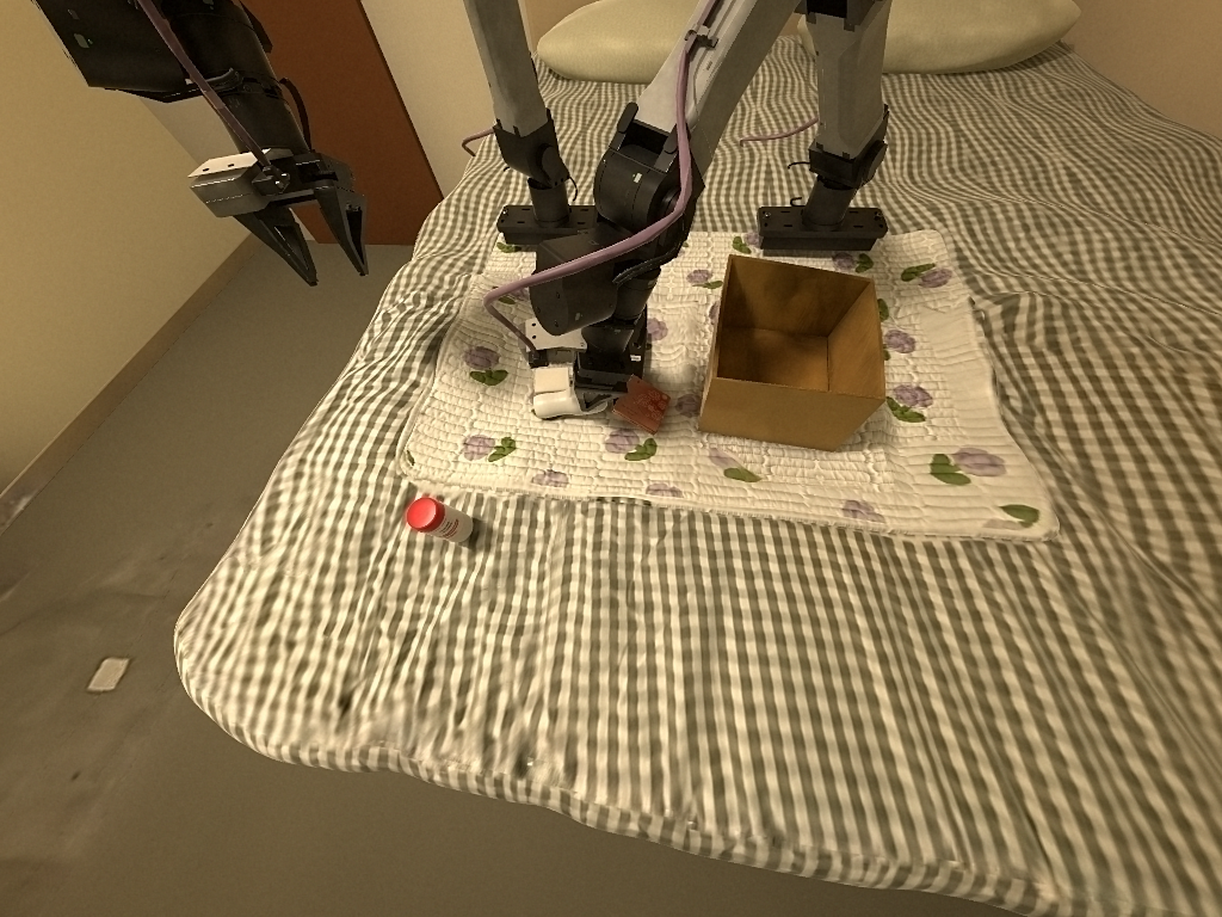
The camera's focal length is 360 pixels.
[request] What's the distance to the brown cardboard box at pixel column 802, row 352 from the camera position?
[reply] Maybe 55.9 centimeters.
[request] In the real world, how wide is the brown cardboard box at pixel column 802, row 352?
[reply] I'd estimate 19.2 centimeters.
